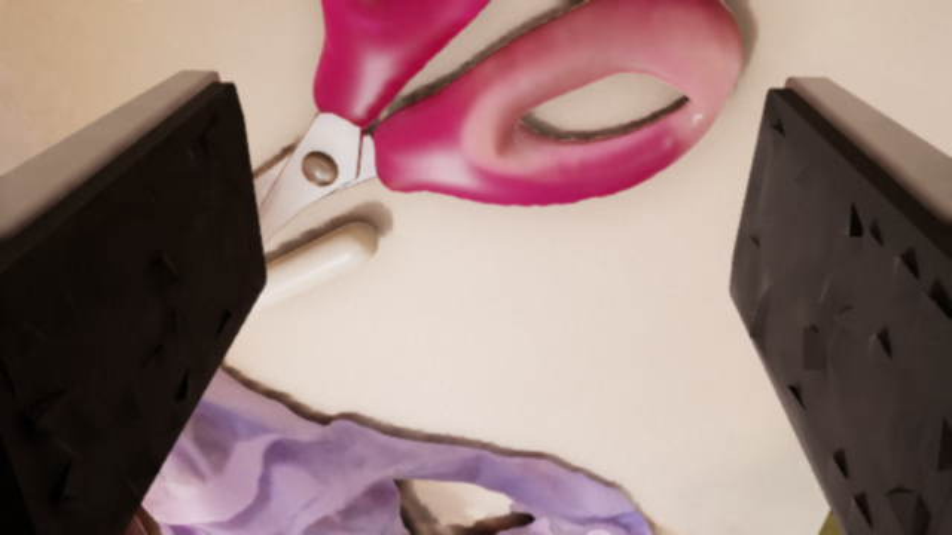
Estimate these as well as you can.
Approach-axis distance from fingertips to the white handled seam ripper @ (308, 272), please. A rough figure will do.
Approx. 4 in
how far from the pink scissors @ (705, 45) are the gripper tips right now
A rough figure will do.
Approx. 3 in
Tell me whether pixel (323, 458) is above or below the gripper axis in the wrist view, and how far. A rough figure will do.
Down: 6 in
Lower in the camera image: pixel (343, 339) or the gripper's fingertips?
Pixel (343, 339)
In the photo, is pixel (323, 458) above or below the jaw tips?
Below
